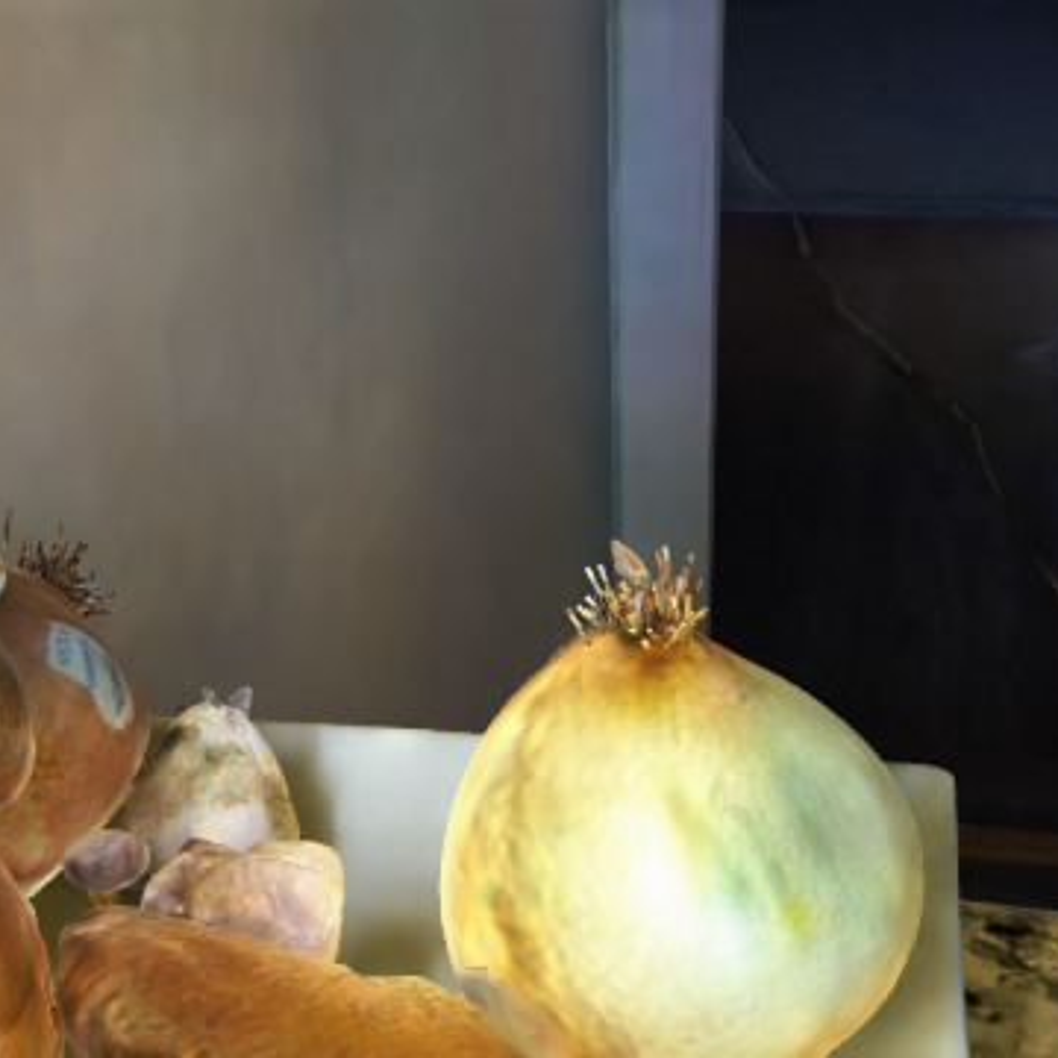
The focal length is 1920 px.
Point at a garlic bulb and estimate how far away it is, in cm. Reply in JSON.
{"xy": [265, 883], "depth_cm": 36.5}
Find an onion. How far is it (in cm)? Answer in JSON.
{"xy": [762, 821], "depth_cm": 31.5}
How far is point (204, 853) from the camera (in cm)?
36.9
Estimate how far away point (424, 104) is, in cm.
107.9
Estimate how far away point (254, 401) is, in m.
0.84
